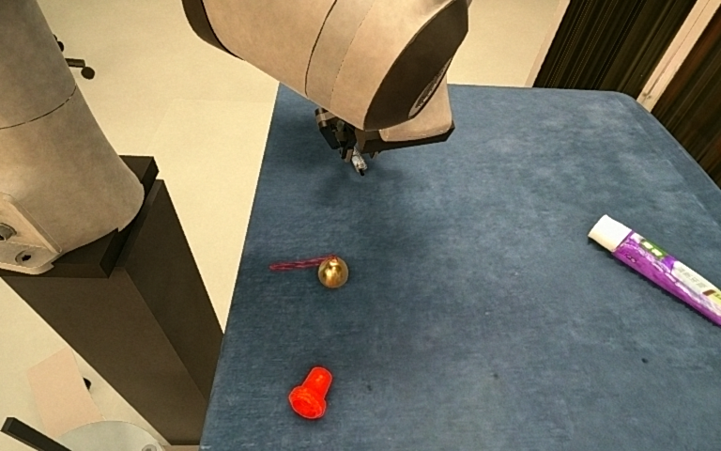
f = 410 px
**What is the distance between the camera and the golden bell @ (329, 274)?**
42.9 centimetres

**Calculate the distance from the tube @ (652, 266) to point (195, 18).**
50.1 centimetres

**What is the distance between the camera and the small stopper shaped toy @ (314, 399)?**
33.3 centimetres

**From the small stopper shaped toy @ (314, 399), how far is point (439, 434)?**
11.1 centimetres

